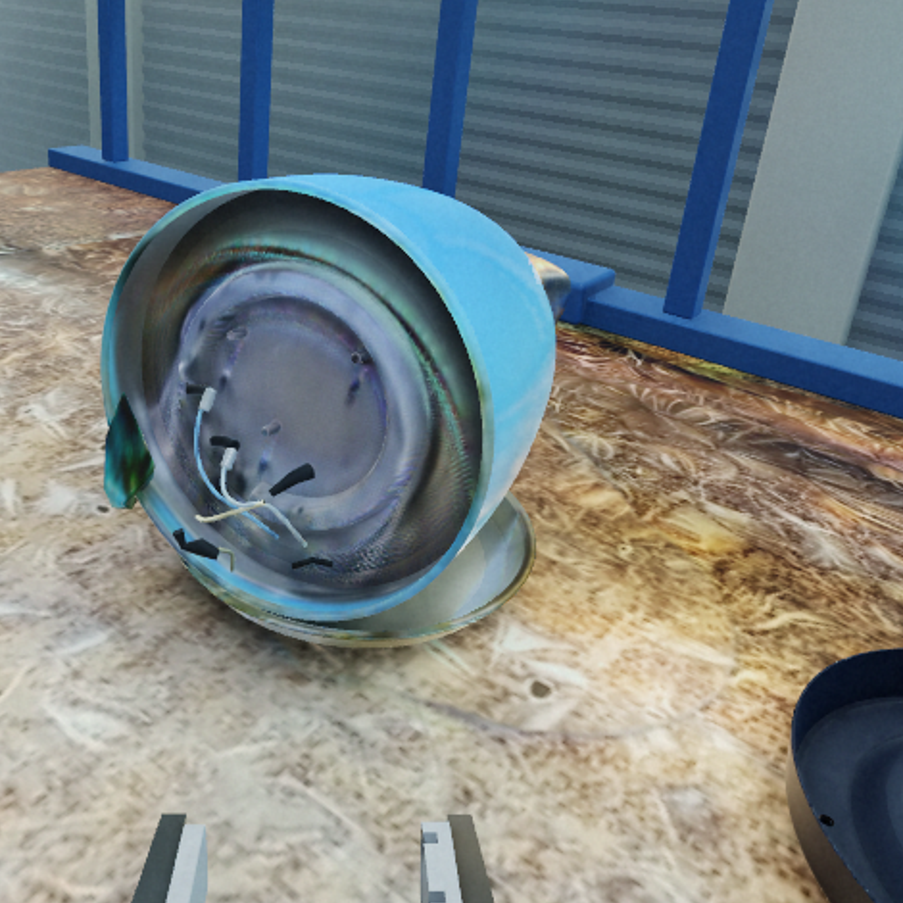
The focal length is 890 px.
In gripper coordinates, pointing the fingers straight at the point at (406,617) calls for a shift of 2.8 cm to the right and 7.8 cm down.
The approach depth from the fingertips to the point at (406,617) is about 20.2 cm.
